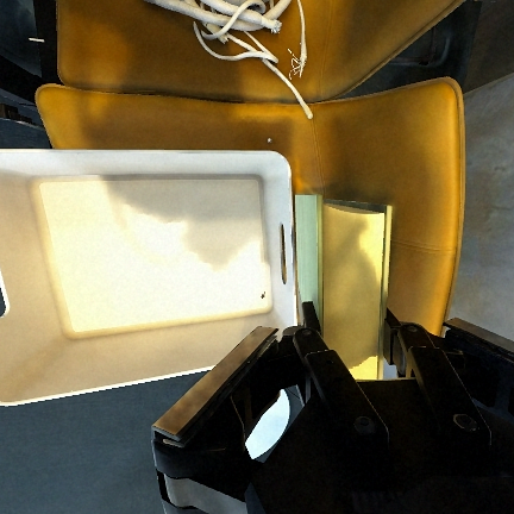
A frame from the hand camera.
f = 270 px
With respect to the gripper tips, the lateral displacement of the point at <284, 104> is 41 mm left.
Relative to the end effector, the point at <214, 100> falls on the left.
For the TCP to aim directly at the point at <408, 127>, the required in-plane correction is 100 mm right and 146 mm up.
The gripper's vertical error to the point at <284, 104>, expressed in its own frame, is 228 mm up.
